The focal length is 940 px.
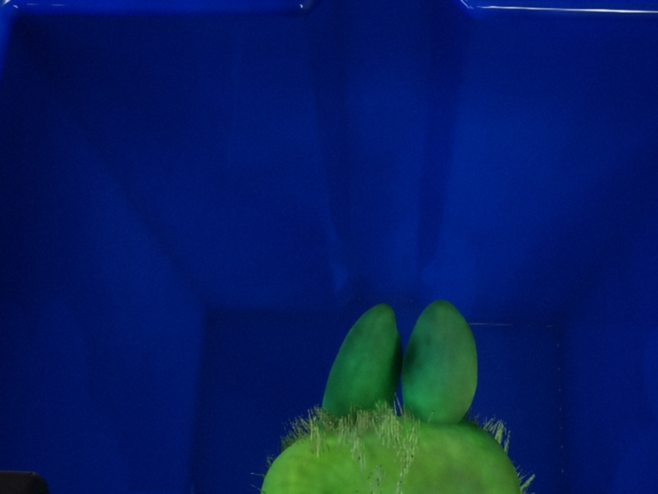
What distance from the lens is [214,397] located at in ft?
0.803

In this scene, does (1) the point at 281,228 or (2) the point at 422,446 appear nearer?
(2) the point at 422,446

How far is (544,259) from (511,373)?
1.66 inches

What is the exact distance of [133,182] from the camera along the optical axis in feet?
0.624

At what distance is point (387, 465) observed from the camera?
0.466 feet

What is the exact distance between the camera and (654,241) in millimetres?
181

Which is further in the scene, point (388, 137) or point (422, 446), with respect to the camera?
point (388, 137)

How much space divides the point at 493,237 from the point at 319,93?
6.2 centimetres

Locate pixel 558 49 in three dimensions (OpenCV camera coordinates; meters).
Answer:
(0.035, -0.030, 0.144)

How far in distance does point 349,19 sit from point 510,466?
0.251 feet

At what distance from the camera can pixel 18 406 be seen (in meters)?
0.145

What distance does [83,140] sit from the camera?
0.170 meters

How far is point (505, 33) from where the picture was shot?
0.142 metres

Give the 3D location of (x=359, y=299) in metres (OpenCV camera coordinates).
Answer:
(0.008, 0.014, 0.253)

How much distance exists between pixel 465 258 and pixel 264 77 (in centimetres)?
7.9

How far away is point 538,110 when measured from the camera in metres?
0.160

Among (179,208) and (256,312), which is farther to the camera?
(256,312)
